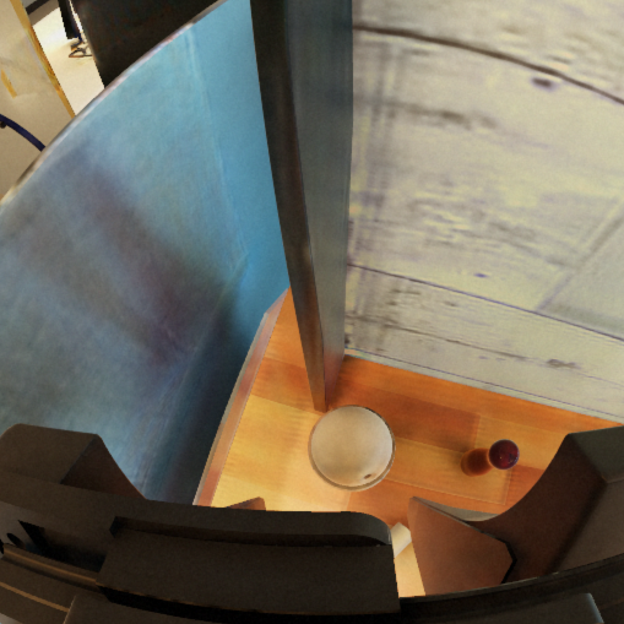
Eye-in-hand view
teleop here, will the wooden ball @ (363, 450) fit between the pads at 6.2 cm open? True or false?
Answer: true
Quick one: depth of the dark red wooden pin @ (502, 457) in cm?
Answer: 19.2 cm
Give me the depth of the wooden ball @ (363, 450). Answer in cm.
Answer: 18.5 cm
